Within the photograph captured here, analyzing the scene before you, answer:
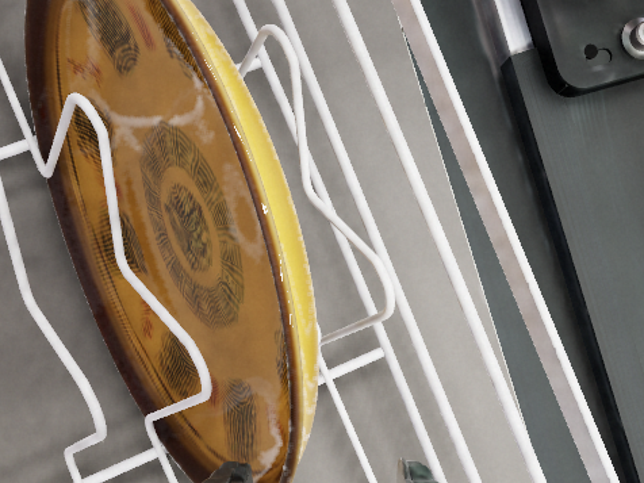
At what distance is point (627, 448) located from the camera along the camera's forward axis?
27.8 cm

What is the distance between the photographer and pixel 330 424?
26.3cm

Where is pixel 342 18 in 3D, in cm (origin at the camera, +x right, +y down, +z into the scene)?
(0.6, -5.8, 20.2)

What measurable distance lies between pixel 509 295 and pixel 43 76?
18.7 centimetres

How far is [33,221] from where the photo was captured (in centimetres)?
26.1

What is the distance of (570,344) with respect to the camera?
294 mm

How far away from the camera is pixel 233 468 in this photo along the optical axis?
0.129 meters

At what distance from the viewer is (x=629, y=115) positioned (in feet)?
0.984

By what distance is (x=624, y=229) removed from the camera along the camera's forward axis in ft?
0.956

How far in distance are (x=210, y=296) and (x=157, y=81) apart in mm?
56

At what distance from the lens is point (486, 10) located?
308mm

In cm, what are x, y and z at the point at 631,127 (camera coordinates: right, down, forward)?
(12.4, -4.4, 29.9)

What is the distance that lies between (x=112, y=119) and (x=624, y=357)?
0.681ft

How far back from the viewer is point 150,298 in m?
0.187

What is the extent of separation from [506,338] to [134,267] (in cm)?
14.8

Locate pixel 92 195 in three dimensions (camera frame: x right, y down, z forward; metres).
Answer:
(-0.075, -0.014, 0.244)

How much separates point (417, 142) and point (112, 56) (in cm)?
12.6
